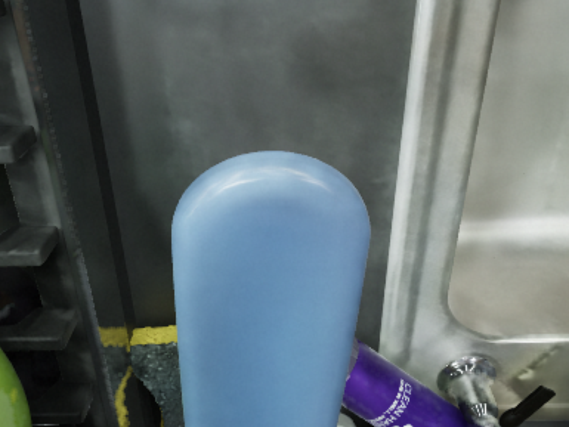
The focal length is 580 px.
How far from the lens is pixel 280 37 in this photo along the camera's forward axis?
1.091 feet

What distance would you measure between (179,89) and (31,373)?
9.22 inches

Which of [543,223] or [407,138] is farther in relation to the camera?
[543,223]

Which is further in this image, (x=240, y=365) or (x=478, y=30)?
(x=478, y=30)

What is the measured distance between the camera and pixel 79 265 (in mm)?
307

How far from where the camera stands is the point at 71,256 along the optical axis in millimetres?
303

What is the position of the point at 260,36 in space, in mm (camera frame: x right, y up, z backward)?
(-14, 102, -331)

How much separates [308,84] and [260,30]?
0.142ft

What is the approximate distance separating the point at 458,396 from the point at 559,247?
190mm

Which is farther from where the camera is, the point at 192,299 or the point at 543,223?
the point at 543,223

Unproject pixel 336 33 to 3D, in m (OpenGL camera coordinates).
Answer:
(0.029, 0.103, -0.333)

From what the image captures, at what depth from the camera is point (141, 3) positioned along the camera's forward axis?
0.318 meters

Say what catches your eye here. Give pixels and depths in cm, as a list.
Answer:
- purple bottle (423, 415): 43.6 cm
- blue utensil (272, 294): 5.2 cm

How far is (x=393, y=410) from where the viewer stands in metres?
0.427

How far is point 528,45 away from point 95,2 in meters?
0.342

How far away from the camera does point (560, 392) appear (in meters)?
0.497

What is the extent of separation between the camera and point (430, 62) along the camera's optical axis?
1.120ft

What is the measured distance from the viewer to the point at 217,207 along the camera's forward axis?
0.046m
